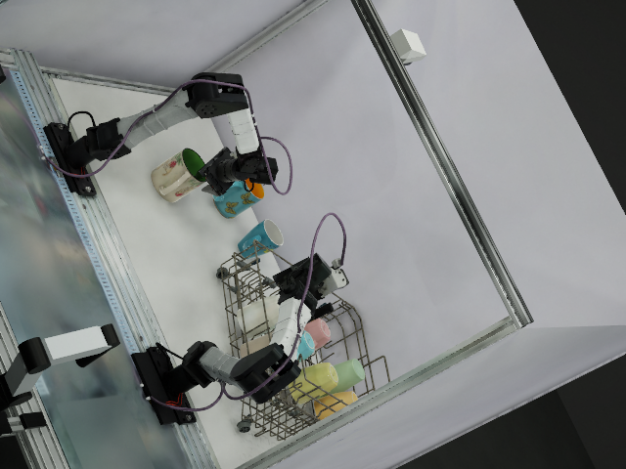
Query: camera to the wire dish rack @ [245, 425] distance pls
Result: ~4.17 m
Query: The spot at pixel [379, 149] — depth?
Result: ~4.67 m
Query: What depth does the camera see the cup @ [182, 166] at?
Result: ~4.41 m
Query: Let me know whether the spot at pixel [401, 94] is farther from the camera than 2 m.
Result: yes
